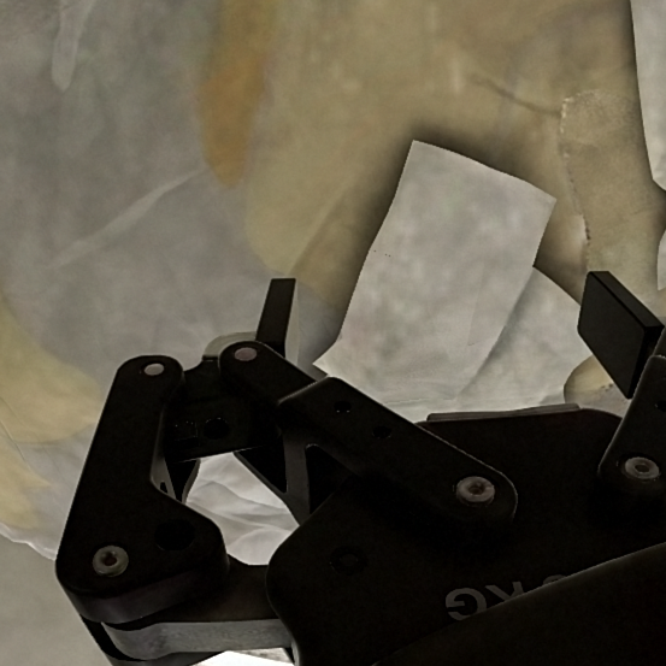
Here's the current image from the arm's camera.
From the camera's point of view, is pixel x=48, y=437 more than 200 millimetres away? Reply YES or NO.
YES

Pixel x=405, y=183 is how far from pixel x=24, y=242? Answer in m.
Roughly 0.173 metres

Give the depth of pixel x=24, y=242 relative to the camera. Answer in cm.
Roughly 22.8 centimetres

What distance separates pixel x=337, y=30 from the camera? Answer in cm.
Roughly 17.6 centimetres

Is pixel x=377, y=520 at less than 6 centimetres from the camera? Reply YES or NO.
NO

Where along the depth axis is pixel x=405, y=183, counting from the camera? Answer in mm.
Roughly 202 millimetres

